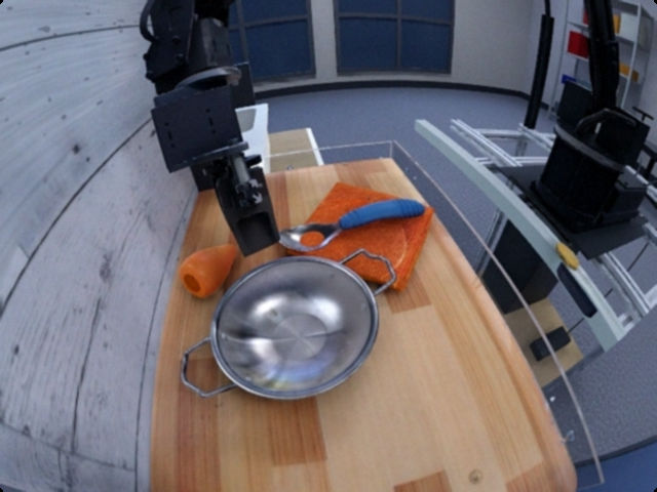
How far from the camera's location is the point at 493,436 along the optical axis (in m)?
0.116

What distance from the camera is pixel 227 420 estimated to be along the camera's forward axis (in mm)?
135

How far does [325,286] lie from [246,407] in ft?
0.312

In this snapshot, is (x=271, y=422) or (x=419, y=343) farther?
(x=419, y=343)

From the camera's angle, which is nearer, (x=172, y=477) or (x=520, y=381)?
(x=172, y=477)

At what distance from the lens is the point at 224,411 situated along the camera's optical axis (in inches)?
5.48

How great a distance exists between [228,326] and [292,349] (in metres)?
0.042

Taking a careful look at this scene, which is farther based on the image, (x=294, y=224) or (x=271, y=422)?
(x=294, y=224)

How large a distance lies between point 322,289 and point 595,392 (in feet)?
3.448

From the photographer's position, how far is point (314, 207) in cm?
27.6

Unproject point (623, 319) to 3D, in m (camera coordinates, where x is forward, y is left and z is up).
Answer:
(0.164, -0.300, -0.075)

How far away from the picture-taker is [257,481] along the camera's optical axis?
10.9cm

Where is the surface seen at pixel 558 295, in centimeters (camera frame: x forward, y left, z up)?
(82.7, -90.0, -19.4)

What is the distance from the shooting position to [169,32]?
105mm

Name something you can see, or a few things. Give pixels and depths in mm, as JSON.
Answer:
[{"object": "silver wok style pan", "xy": [260, 334], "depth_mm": 175}, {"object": "orange carrot", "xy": [198, 280], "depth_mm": 182}, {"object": "spoon", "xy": [356, 216], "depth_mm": 227}]

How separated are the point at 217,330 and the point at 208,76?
141mm

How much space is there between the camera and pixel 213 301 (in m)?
0.199

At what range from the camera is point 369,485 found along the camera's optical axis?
10.7cm
